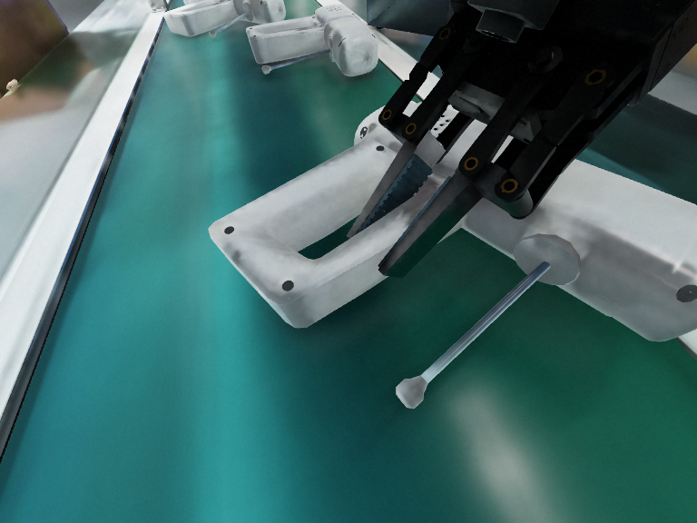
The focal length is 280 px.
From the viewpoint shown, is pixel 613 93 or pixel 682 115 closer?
pixel 613 93

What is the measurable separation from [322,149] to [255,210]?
18.6cm

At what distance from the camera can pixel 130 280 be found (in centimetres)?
23.6

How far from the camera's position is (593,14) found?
0.10 metres

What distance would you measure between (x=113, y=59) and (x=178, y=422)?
2.578 feet

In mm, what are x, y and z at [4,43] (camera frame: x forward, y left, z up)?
(576, 703, 445)

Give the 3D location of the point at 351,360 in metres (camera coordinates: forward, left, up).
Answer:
(0.183, -0.002, -0.064)

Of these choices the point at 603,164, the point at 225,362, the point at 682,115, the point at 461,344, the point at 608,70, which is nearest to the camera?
the point at 608,70

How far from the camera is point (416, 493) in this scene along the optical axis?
0.14m

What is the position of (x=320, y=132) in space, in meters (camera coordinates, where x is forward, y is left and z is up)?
(0.357, 0.035, 0.164)

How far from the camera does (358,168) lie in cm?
19.2

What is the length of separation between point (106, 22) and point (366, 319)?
1184mm

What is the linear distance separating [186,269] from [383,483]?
0.21 metres

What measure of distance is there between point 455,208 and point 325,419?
0.14 metres

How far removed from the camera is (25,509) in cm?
14.9

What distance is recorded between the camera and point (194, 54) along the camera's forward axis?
1.889ft

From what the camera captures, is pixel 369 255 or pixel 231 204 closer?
pixel 369 255

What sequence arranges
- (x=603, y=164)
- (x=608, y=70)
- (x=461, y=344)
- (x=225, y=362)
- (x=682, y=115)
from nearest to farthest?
(x=608, y=70) → (x=461, y=344) → (x=225, y=362) → (x=603, y=164) → (x=682, y=115)

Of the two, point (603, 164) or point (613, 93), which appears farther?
point (603, 164)

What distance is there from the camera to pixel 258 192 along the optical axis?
29.3 cm

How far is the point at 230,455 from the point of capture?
0.514ft

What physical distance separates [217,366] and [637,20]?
10.07 inches

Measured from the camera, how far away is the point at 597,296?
5.75 inches
